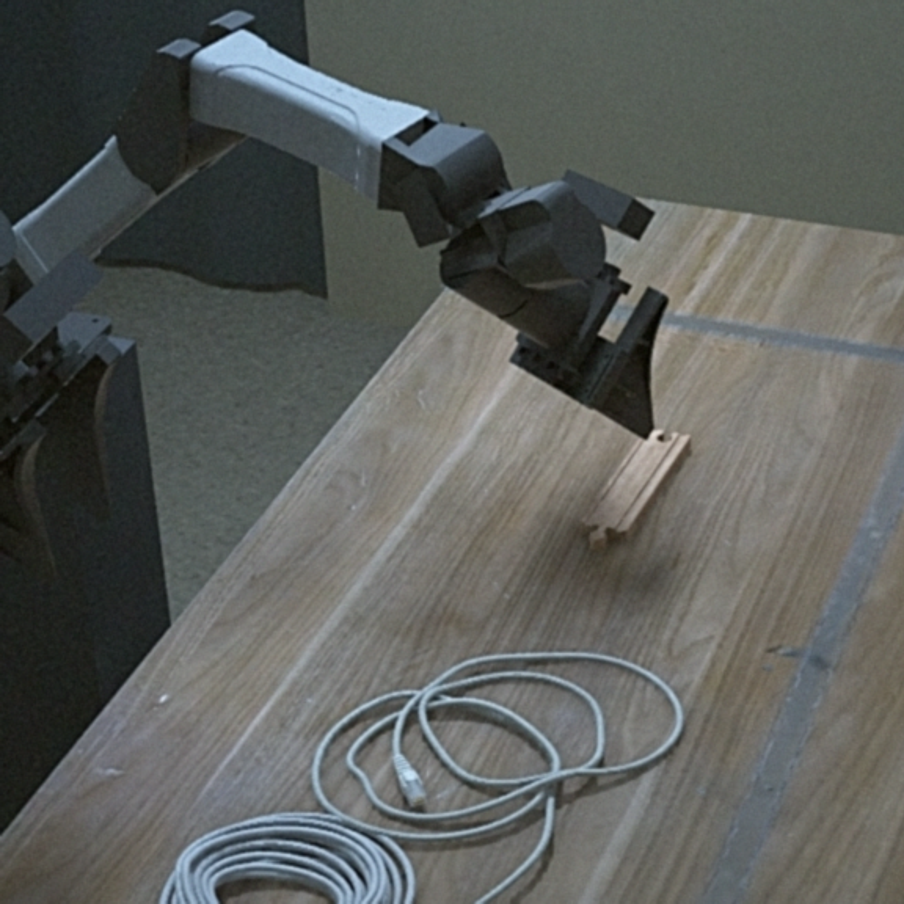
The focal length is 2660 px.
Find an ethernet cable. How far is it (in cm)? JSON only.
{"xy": [226, 863], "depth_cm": 173.1}
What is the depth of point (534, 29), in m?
3.792
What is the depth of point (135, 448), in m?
2.385
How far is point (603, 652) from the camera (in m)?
1.947
